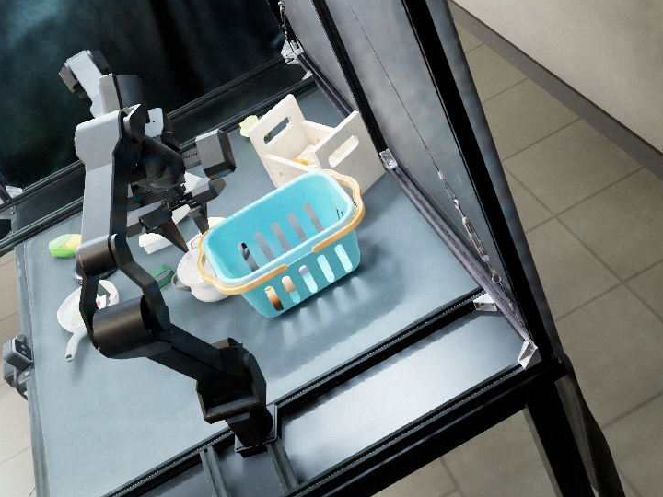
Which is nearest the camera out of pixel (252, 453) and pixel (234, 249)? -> pixel (252, 453)
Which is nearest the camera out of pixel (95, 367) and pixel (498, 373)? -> pixel (498, 373)
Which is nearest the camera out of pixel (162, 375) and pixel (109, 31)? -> pixel (162, 375)
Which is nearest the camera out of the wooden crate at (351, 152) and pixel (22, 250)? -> wooden crate at (351, 152)
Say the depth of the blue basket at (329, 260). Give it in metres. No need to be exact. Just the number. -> 1.5
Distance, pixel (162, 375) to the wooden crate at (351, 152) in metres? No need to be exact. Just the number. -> 0.5
